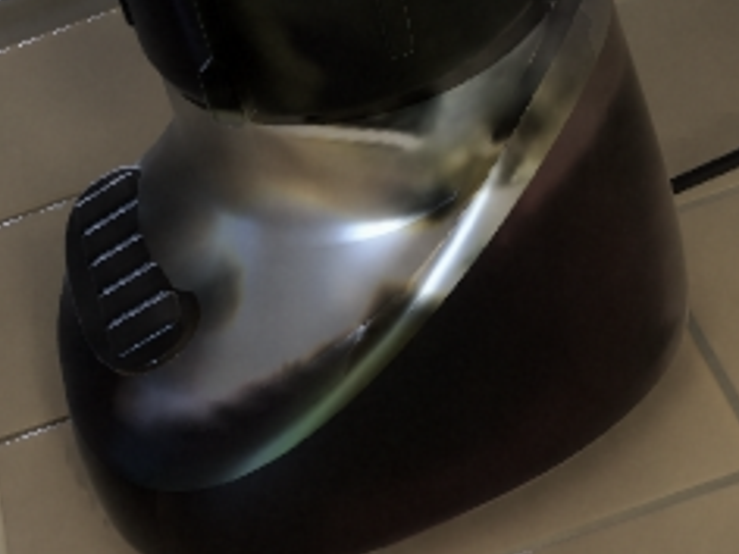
Query: Need depth of the blender @ [233, 320] from the camera.
Result: 533 mm
Query: distance the spot at pixel [233, 248] and the blender @ [233, 320]
Result: 19 mm
Query: depth from camera for the spot at pixel [671, 467]
Result: 569 mm
Query: Work out how far the spot at pixel [201, 521] is from the camera's viewpoint.
Result: 545 mm
Query: How far back from the lens is the spot at pixel [361, 392]?
Result: 526 mm
